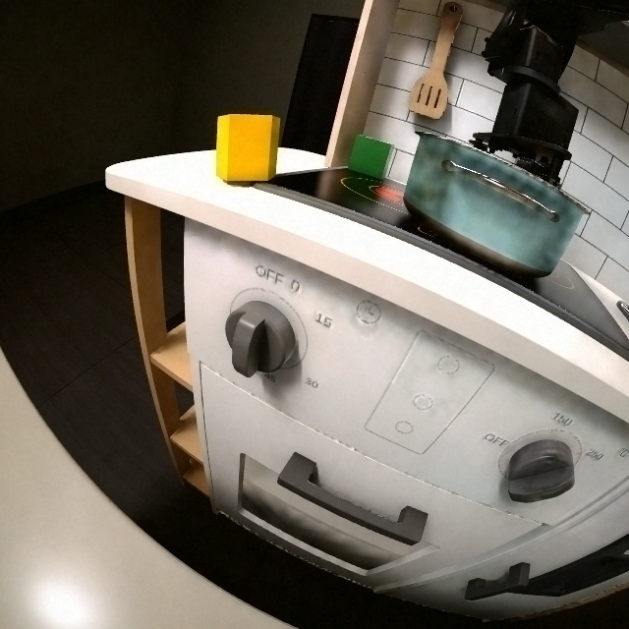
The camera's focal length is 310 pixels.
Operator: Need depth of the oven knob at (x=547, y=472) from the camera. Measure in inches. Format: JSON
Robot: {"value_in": 4.5}
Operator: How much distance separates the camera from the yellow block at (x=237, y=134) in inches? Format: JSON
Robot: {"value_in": 5.9}
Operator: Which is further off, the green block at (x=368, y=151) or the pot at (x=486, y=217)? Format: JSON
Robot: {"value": "green block"}
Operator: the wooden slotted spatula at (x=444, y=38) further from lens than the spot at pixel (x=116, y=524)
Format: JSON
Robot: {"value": true}
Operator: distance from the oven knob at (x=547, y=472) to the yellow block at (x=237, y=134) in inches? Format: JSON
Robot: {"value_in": 9.9}
